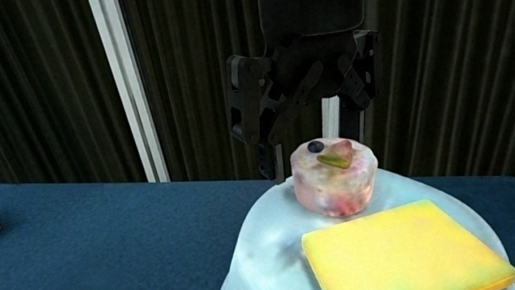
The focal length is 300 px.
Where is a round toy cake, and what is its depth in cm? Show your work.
Pixel: (338, 167)
Edge pixels: (292, 177), (375, 177)
Apparent span = 375 − 292 = 83 px
True span ≈ 6.3 cm
Depth = focal length × true span / apparent span = 300 × 6.3 / 83 = 22.8 cm
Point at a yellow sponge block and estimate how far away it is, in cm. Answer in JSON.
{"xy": [404, 257], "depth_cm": 17.8}
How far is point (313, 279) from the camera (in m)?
0.184
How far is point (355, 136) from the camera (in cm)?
27.9
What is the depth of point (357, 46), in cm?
24.9
